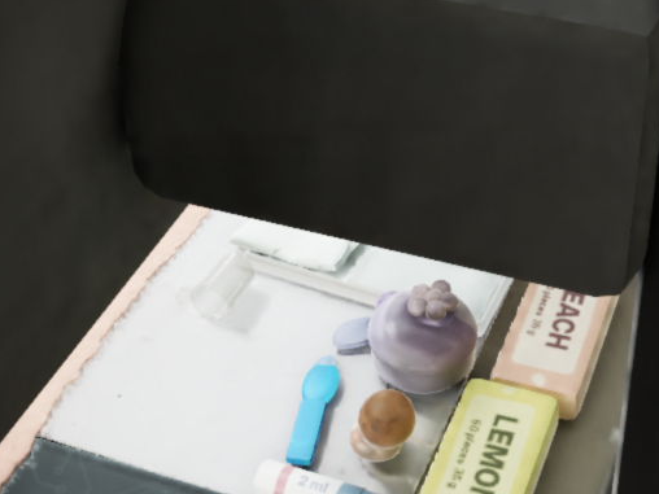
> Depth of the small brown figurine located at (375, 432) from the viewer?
About 53.2 cm.
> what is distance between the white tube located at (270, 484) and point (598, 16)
Looks like 32.1 cm.
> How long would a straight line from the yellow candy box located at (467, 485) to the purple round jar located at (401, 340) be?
About 7.1 cm, straight-line.
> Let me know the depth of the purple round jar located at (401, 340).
56.7 cm.
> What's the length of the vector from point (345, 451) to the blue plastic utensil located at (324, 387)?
That's roughly 3.2 cm.
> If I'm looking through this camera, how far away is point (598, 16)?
It's 24.8 cm away.
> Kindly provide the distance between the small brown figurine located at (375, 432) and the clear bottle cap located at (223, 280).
roughly 11.7 cm
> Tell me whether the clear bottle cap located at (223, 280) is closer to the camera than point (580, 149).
No.
